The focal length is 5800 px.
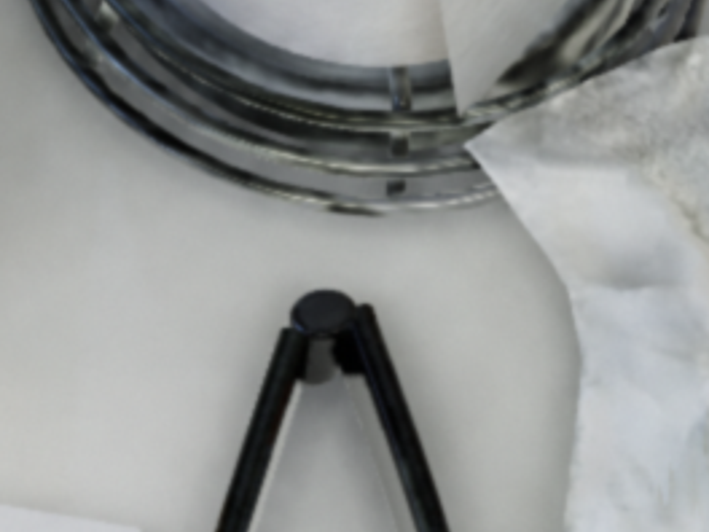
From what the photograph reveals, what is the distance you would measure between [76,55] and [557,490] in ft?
0.527

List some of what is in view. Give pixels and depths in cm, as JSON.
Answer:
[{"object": "white napkin", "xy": [653, 189], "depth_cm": 137.5}, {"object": "paper towel holder", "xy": [417, 100], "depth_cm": 137.9}]

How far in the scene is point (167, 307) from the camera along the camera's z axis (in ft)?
4.490

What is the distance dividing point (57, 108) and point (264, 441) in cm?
11.9

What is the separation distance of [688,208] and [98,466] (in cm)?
15.5

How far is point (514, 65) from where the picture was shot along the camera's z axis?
1382mm

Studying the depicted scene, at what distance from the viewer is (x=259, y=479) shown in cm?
131.7

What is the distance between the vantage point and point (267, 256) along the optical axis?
4.523 ft

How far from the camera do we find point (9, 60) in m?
1.402

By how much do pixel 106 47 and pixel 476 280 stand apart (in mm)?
105

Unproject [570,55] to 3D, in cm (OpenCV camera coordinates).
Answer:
(5.2, -5.1, 139.5)

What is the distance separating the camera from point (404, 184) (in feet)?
4.536

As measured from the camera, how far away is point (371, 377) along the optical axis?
1.335 metres

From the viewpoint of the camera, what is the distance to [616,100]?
1380mm

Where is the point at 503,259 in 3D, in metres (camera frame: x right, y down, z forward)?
(0.036, -0.002, 1.384)
